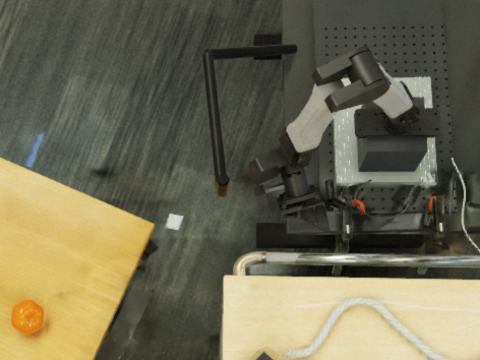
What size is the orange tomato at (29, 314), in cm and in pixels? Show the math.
Real size ~ 8.4 cm
Endpoints: (15, 329), (39, 305)
Size in the image = sqrt((39 - 15)**2 + (329 - 305)**2) = 34 px
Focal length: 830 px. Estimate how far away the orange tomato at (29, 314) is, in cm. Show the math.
Distance = focal length * real size / size in the image = 830 * 8.4 / 34 = 205.1 cm
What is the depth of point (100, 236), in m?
2.16
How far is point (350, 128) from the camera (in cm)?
211.2
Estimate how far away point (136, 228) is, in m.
2.16
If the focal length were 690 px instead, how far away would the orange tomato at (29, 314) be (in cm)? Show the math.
Distance = focal length * real size / size in the image = 690 * 8.4 / 34 = 170.5 cm
